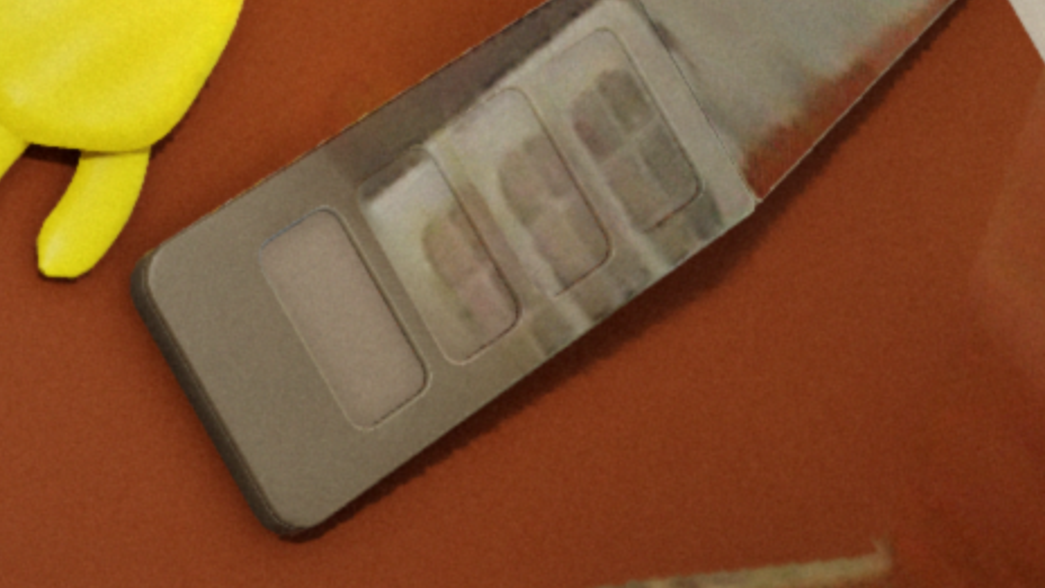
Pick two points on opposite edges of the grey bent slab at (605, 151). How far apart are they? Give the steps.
True size: about 9.8 cm
Opposite edges: (517, 20), (681, 263)
Apparent size = sqrt((681 - 517)^2 + (263 - 20)^2) = 293 px
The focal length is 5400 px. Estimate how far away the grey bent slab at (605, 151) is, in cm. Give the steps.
Distance from the camera = focal length * true size / apparent size = 5400 * 9.8 / 293 = 180.6 cm
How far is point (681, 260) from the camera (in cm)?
181.5
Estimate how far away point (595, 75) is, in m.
1.822
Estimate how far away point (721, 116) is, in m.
1.835
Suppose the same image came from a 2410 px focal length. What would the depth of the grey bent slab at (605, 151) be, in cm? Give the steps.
Distance from the camera = focal length * true size / apparent size = 2410 * 9.8 / 293 = 80.6 cm
